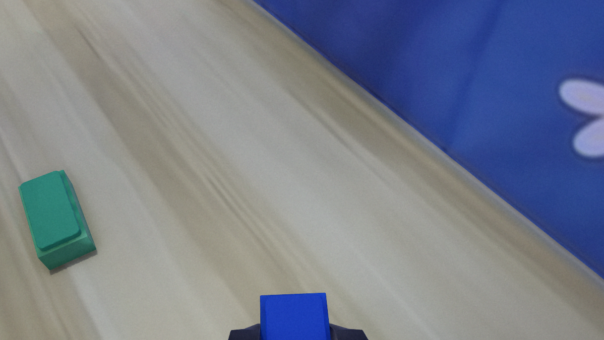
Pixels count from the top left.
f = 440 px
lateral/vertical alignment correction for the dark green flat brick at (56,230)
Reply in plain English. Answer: Depth aside, aligning with the dark green flat brick at (56,230) needs a move of 6.0 inches to the left and 1.7 inches up.
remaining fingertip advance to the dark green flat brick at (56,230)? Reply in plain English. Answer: The dark green flat brick at (56,230) lies ahead of the gripper tips, along the gripper axis, by 2.6 inches.
